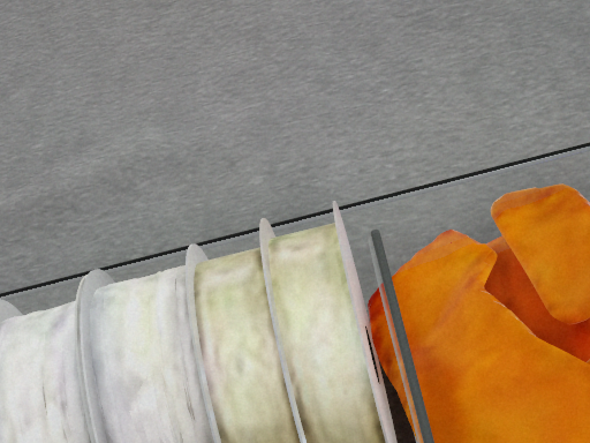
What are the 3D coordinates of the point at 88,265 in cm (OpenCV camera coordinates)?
(-7.2, 1.5, 45.9)

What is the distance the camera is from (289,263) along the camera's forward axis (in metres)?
0.34

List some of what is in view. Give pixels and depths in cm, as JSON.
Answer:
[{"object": "yellowish roll", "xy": [322, 358], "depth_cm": 32.2}, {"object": "pale yellow spool", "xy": [228, 357], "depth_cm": 32.3}]

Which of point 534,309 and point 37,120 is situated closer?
point 534,309

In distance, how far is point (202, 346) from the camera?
0.33m

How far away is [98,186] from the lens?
0.48 m

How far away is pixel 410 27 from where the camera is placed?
0.51 meters

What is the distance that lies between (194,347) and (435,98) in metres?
0.19

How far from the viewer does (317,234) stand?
0.35 m

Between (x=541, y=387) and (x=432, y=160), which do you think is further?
(x=432, y=160)

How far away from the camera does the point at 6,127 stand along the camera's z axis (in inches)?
20.31

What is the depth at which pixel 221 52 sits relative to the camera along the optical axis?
1.702 feet

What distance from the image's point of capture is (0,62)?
0.54 metres

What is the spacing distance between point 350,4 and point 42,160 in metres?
0.14

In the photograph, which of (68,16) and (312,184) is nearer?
(312,184)

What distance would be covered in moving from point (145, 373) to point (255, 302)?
3.2 centimetres

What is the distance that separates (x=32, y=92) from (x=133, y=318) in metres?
0.22

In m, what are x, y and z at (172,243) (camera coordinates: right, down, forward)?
(-0.043, 0.008, 0.458)
